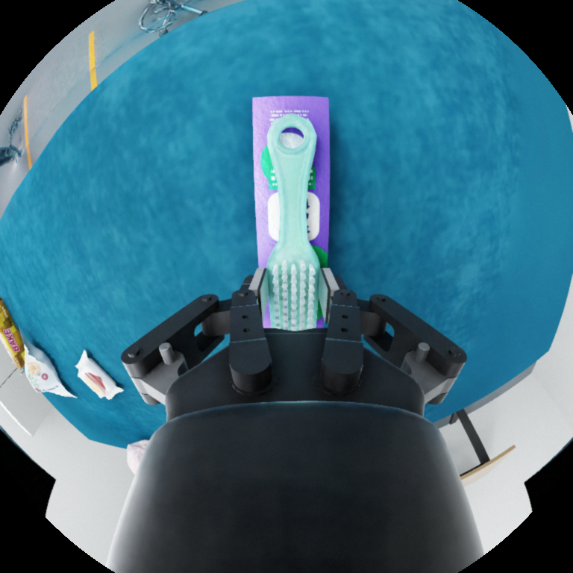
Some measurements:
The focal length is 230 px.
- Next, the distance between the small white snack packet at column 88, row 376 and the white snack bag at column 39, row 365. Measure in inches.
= 7.8
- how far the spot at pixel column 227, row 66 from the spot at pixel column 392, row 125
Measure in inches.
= 6.1
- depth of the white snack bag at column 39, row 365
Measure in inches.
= 10.7
